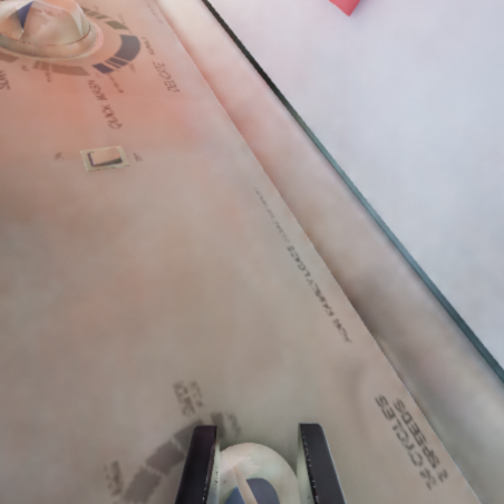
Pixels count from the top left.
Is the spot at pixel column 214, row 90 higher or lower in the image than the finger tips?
Higher
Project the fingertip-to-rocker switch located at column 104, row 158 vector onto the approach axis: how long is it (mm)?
86 millimeters
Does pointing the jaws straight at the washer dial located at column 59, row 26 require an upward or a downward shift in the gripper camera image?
Up
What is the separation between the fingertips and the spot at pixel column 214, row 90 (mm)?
235 millimeters
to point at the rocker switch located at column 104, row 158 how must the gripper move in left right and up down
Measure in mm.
Left 78 millimeters and up 95 millimeters
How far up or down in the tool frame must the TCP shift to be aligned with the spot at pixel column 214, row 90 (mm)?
Up 154 millimeters
